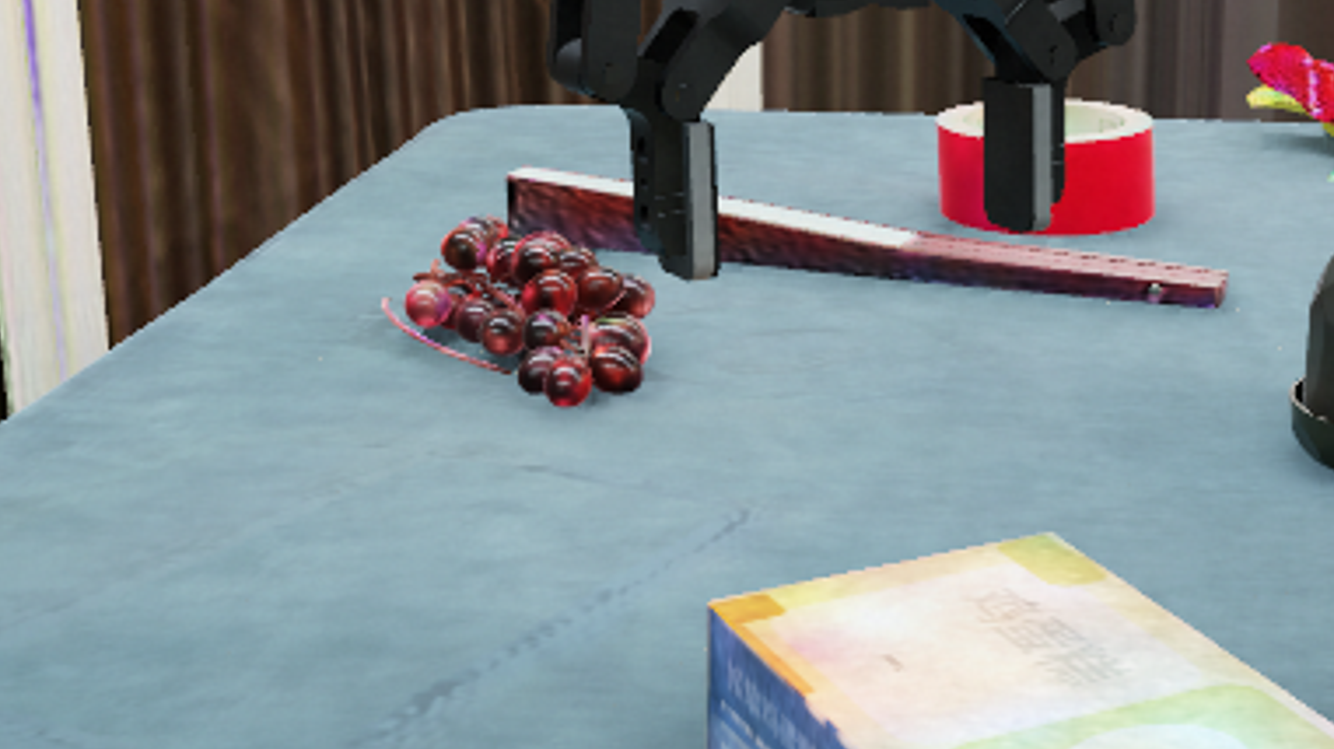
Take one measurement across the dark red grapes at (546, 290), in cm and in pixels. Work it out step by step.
True size ≈ 4.7 cm
Opposite edges: (515, 353), (570, 243)
Size in the image = √((570 - 515)² + (353 - 243)²) = 123 px
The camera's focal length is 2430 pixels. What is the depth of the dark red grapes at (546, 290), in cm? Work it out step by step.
Depth = focal length · true size / size in the image = 2430 · 4.7 / 123 = 92.9 cm
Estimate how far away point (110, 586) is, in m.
0.702
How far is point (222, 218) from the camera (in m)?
1.349
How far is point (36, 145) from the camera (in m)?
1.281
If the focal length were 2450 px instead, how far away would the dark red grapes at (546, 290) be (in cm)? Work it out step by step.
Depth = focal length · true size / size in the image = 2450 · 4.7 / 123 = 93.6 cm
